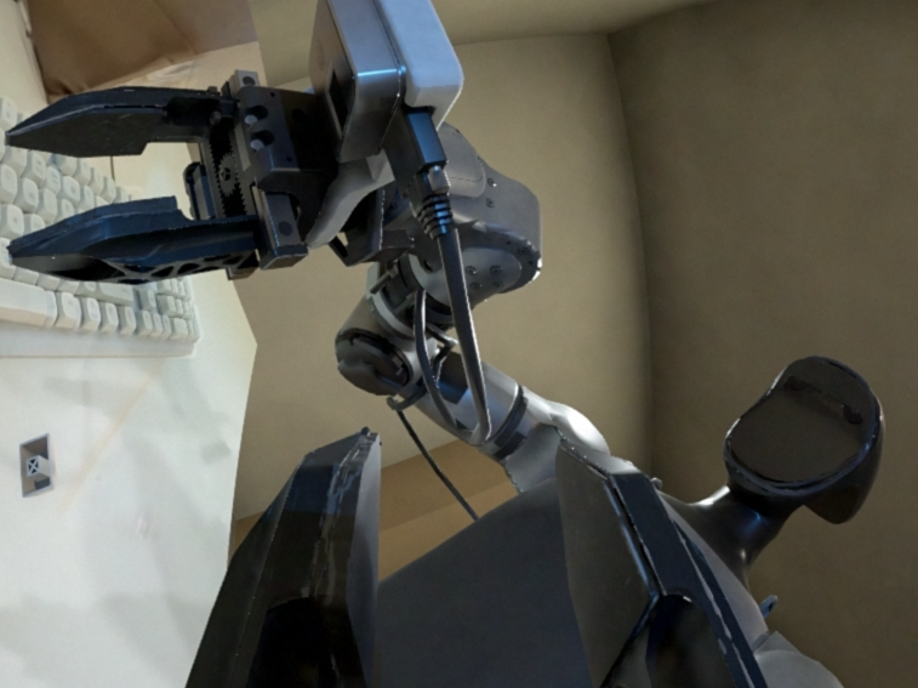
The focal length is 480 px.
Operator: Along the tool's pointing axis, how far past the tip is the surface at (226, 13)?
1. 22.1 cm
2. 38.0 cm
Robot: 1
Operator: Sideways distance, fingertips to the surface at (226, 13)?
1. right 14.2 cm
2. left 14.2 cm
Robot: 2
